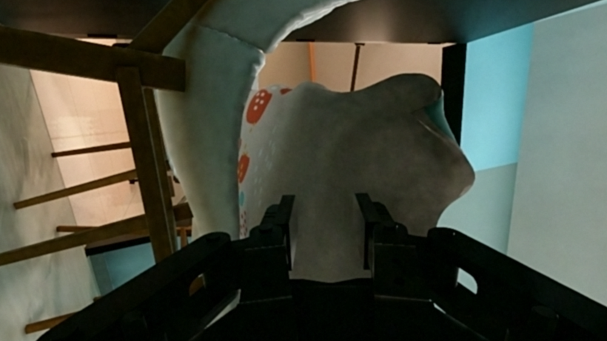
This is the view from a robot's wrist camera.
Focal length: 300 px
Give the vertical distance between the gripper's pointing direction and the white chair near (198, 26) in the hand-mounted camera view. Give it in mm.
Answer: Up: 116 millimeters
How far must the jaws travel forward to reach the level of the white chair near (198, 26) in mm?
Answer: Approx. 197 millimeters
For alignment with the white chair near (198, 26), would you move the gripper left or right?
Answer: Left
